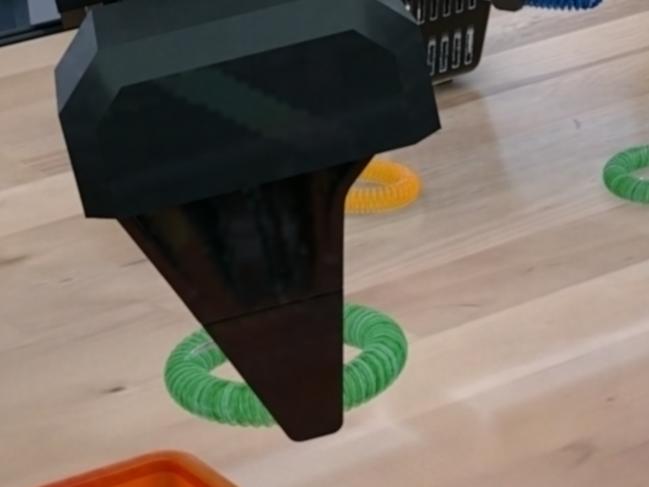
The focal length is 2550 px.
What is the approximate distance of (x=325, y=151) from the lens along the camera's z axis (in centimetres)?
42.0

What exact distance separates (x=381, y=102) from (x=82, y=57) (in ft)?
0.168

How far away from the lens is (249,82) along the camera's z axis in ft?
1.362

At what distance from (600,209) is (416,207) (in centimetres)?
6.7

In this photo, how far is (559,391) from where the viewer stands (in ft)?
2.504

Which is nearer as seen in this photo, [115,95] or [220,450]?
[115,95]

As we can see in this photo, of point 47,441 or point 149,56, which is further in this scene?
point 47,441

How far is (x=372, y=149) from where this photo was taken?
0.421m

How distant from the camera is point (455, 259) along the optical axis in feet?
2.866

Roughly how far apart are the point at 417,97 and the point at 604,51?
2.252 feet

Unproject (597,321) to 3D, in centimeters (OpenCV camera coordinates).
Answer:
(8.7, 2.5, 81.2)

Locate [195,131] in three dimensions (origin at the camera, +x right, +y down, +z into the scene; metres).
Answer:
(-0.021, -0.018, 0.416)

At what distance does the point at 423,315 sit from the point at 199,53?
0.420 metres

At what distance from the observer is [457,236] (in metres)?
0.895

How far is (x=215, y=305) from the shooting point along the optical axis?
483 millimetres

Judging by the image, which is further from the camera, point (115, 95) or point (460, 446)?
point (460, 446)

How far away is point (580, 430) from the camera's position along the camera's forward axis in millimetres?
736

